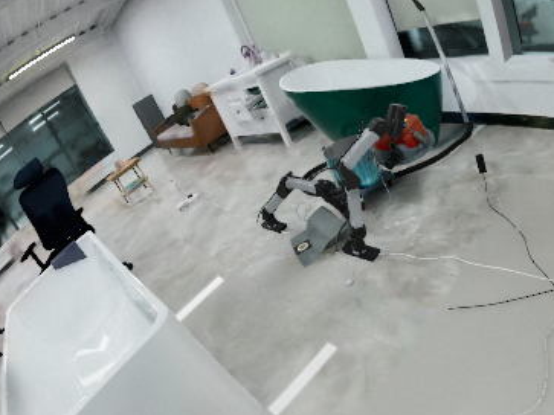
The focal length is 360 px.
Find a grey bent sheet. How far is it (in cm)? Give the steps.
Pixel: (321, 220)
Edges: (297, 256), (337, 217)
Span in pixels = √((337 − 297)² + (256 − 217)²) = 56 px
Real span ≈ 28.7 cm
Distance = focal length × real span / span in pixels = 360 × 28.7 / 56 = 184.5 cm
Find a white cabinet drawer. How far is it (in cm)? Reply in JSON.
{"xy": [244, 106], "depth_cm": 293.8}
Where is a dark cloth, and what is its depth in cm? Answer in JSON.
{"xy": [75, 252], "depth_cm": 175.0}
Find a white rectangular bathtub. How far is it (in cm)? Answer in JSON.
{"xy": [67, 382], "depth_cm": 142.8}
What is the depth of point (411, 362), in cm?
115.3
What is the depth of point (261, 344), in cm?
146.5
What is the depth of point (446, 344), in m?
1.156
